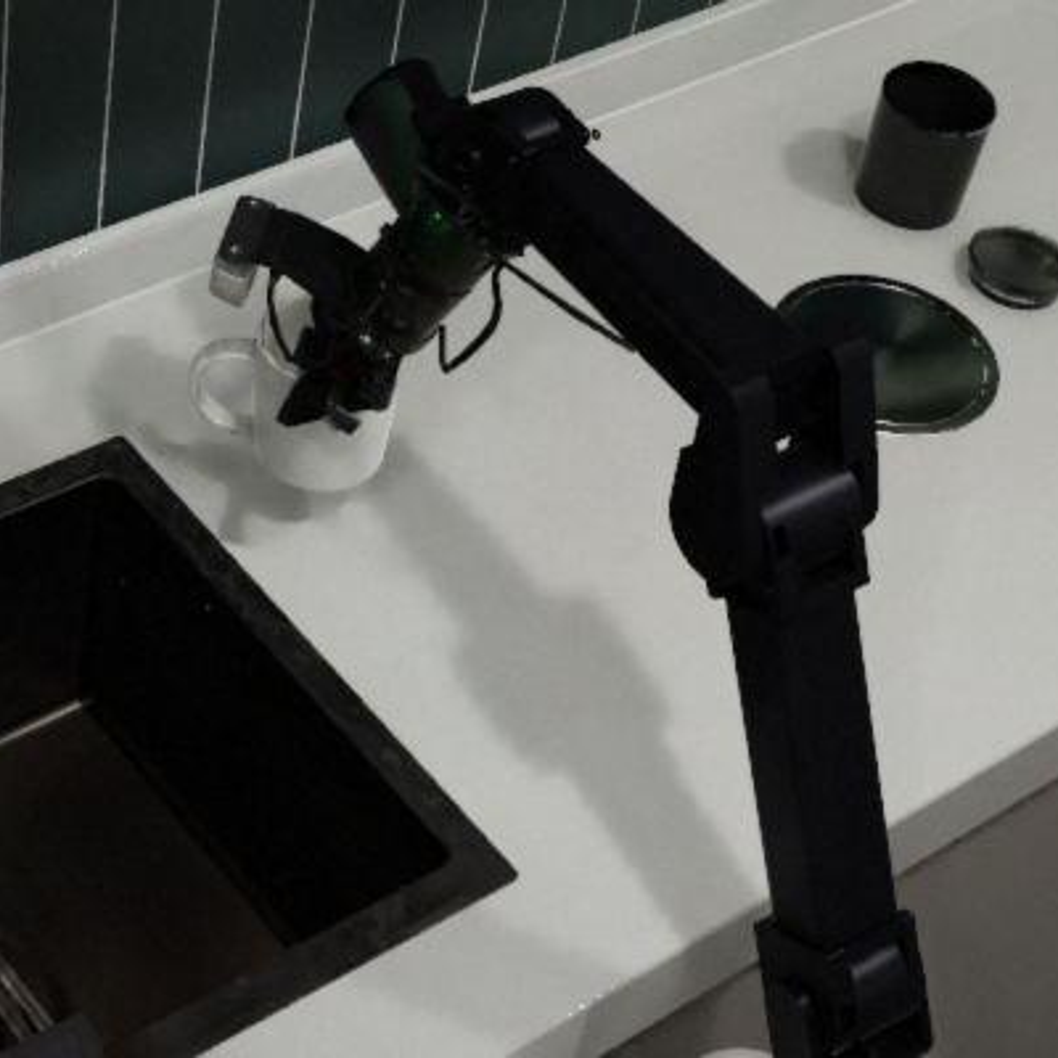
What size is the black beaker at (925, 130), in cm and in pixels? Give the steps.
True size ≈ 12.2 cm
Endpoints: (890, 224), (951, 66)
Size in pixels = √((951 − 890)² + (224 − 66)²) = 169 px
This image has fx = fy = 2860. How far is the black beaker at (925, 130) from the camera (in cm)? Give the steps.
Distance = focal length × true size ÷ size in pixels = 2860 × 12.2 ÷ 169 = 206.5 cm
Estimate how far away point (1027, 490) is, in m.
1.905
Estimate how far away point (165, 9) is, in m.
1.753
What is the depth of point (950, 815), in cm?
174.0
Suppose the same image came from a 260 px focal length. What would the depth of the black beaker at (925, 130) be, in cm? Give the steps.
Distance = focal length × true size ÷ size in pixels = 260 × 12.2 ÷ 169 = 18.8 cm
